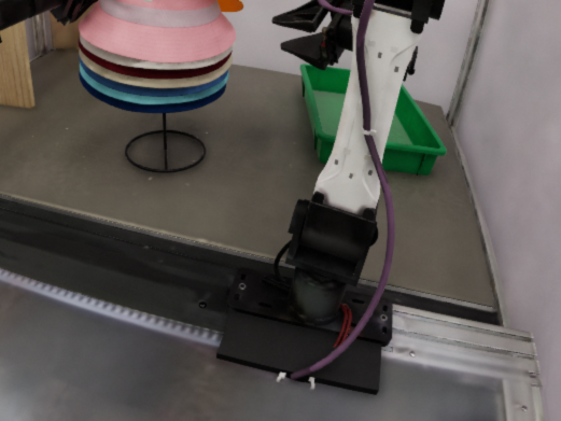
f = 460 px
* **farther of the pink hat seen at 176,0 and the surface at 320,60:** The surface at 320,60
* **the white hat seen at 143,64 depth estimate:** 571 mm
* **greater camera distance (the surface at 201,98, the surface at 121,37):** The surface at 201,98
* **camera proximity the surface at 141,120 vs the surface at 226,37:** The surface at 226,37
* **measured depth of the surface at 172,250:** 625 mm
